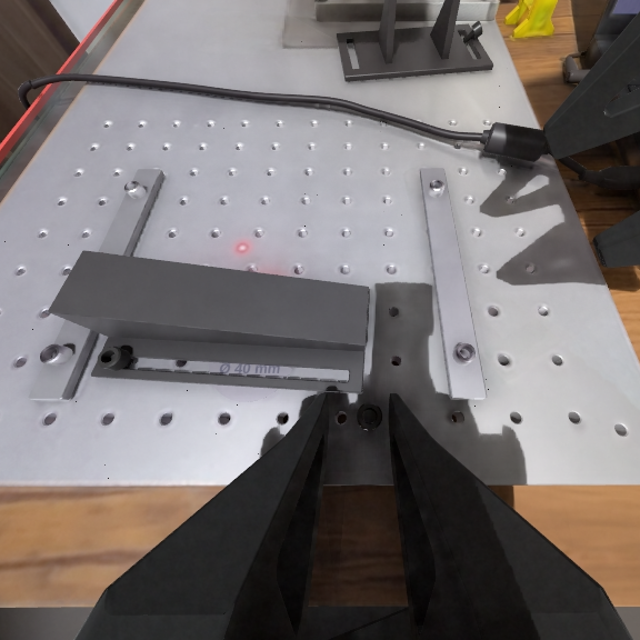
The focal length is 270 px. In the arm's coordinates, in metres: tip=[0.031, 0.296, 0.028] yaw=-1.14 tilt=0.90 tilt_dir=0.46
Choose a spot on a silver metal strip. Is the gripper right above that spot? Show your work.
Silver metal strip: at (460, 331)
Going straight down, the gripper lands at: (359, 407)
Error right in the image ≈ 0.047 m
Error up in the image ≈ 0.033 m
Image right, in the arm's axes = (cos(yaw), sin(yaw)) = (cos(-1.14), sin(-1.14)) = (0.418, -0.909)
Image up, in the arm's axes = (-sin(yaw), cos(yaw)) = (0.909, 0.418)
Move = error right × image right + error up × image up = 0.047 × (0.418, -0.909) + 0.033 × (0.909, 0.418) = (0.050, -0.029) m
New position = tip + move = (0.031, 0.296) + (0.050, -0.029) = (0.081, 0.267) m
Length of the move = √(0.050² + (-0.029)²) = 0.058 m
Lined up (within 0.02 m)? 0.058 ≥ 0.02, so no
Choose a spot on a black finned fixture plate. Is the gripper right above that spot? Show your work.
Black finned fixture plate: at (426, 55)
Going straight down, the gripper lands at: (359, 407)
Error right in the image ≈ 0.056 m
Error up in the image ≈ 0.280 m
Image right, in the arm's axes = (cos(yaw), sin(yaw)) = (cos(-1.14), sin(-1.14)) = (0.418, -0.909)
Image up, in the arm's axes = (-sin(yaw), cos(yaw)) = (0.909, 0.418)
Move = error right × image right + error up × image up = 0.056 × (0.418, -0.909) + 0.280 × (0.909, 0.418) = (0.278, 0.066) m
New position = tip + move = (0.031, 0.296) + (0.278, 0.066) = (0.309, 0.362) m
Length of the move = √(0.278² + 0.066²) = 0.286 m
Lined up (within 0.02 m)? 0.286 ≥ 0.02, so no
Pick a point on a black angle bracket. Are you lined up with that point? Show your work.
Black angle bracket: at (223, 305)
Going straight down, the gripper lands at: (359, 407)
Error right in the image ≈ -0.056 m
Error up in the image ≈ 0.039 m
Image right, in the arm's axes = (cos(yaw), sin(yaw)) = (cos(-1.14), sin(-1.14)) = (0.418, -0.909)
Image up, in the arm's axes = (-sin(yaw), cos(yaw)) = (0.909, 0.418)
Move = error right × image right + error up × image up = -0.056 × (0.418, -0.909) + 0.039 × (0.909, 0.418) = (0.012, 0.067) m
New position = tip + move = (0.031, 0.296) + (0.012, 0.067) = (0.043, 0.363) m
Length of the move = √(0.012² + 0.067²) = 0.068 m
Lined up (within 0.02 m)? 0.068 ≥ 0.02, so no
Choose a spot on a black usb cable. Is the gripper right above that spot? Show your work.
Black usb cable: at (518, 137)
Going straight down, the gripper lands at: (359, 407)
Error right in the image ≈ 0.097 m
Error up in the image ≈ 0.154 m
Image right, in the arm's axes = (cos(yaw), sin(yaw)) = (cos(-1.14), sin(-1.14)) = (0.418, -0.909)
Image up, in the arm's axes = (-sin(yaw), cos(yaw)) = (0.909, 0.418)
Move = error right × image right + error up × image up = 0.097 × (0.418, -0.909) + 0.154 × (0.909, 0.418) = (0.181, -0.024) m
New position = tip + move = (0.031, 0.296) + (0.181, -0.024) = (0.212, 0.272) m
Length of the move = √(0.181² + (-0.024)²) = 0.183 m
Lined up (within 0.02 m)? 0.183 ≥ 0.02, so no
